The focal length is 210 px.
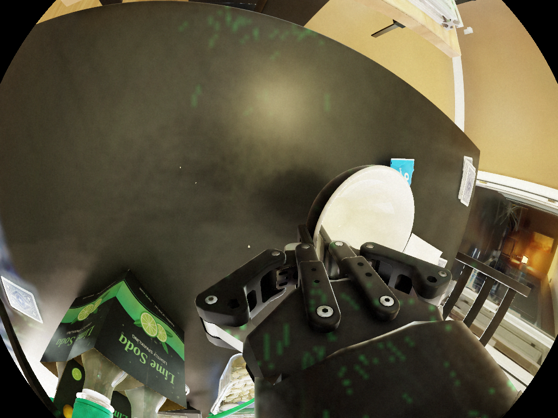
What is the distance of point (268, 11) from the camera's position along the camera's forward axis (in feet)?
0.783

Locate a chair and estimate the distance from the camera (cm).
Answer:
(480,268), 58.7 cm

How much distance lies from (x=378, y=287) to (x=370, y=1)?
31.3 centimetres

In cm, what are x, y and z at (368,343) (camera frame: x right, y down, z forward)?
(1.9, 2.9, 3.6)

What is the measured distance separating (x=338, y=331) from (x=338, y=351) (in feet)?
0.096

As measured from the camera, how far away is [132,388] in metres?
0.098

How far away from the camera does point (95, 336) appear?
91 mm

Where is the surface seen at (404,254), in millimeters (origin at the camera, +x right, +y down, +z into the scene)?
(73, 27, 105)

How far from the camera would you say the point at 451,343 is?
2.7cm

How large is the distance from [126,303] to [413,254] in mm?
427

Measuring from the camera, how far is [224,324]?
0.245 feet

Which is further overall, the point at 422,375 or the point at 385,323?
the point at 385,323

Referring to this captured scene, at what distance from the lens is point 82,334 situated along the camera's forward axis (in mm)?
99

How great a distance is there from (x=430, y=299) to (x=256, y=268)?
9.0cm

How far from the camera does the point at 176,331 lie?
0.203 m

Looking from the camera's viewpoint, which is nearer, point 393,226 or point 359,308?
point 359,308

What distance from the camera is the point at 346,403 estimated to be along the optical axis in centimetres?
2.4

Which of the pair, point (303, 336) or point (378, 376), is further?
point (303, 336)
